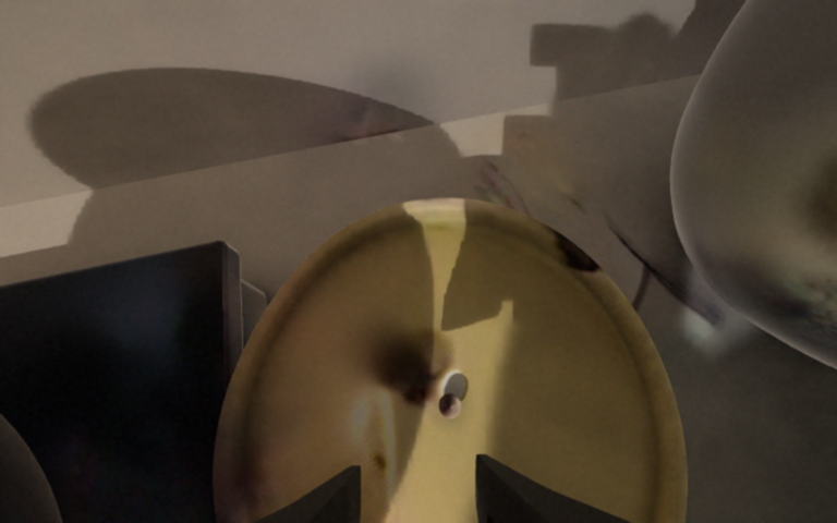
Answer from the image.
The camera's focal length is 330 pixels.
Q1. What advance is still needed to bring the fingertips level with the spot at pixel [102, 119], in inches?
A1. 6.4 in

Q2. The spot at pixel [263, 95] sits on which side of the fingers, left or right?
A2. left

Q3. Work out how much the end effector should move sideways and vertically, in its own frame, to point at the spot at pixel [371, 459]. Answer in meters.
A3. 0.021 m left, 0.026 m down

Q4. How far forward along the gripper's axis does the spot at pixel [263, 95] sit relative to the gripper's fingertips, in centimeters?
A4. 17.5 cm

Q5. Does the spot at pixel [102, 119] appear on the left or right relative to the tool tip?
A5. left

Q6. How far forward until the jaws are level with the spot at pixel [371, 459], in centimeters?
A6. 5.4 cm

